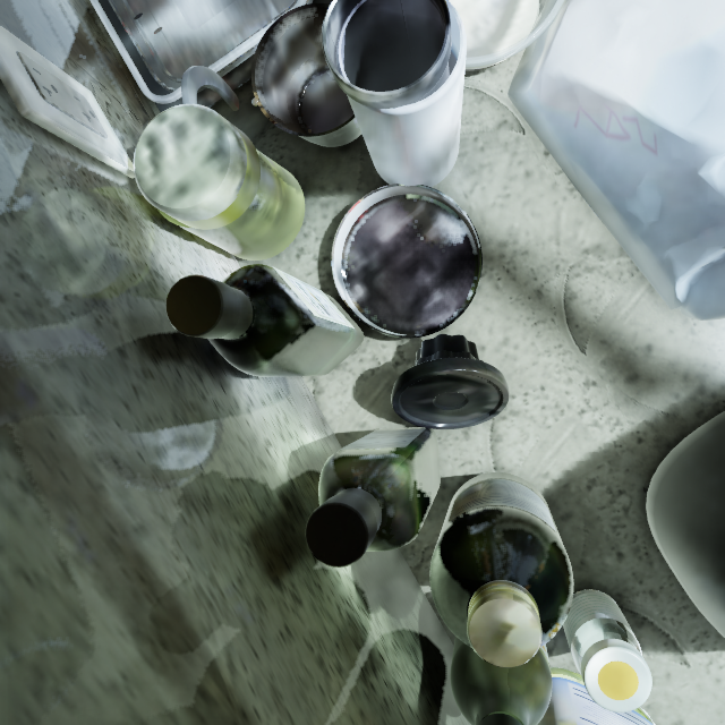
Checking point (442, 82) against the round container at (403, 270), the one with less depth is point (442, 82).
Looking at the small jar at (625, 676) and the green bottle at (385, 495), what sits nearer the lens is the green bottle.
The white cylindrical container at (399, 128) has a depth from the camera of 16.3 inches.
